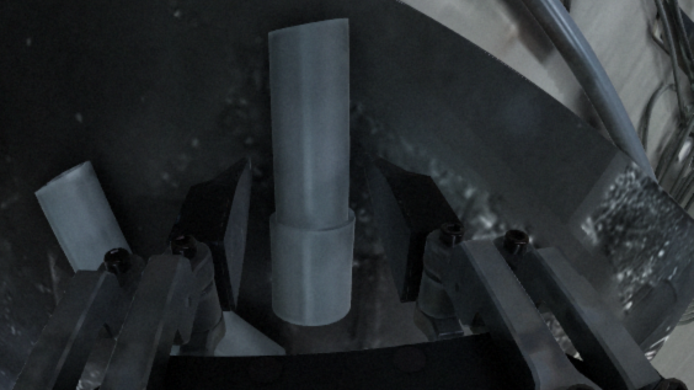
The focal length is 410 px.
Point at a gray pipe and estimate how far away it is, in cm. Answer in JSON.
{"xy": [320, 64], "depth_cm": 12.0}
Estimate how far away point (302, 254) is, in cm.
13.4
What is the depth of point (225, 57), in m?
0.14
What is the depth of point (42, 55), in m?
0.14
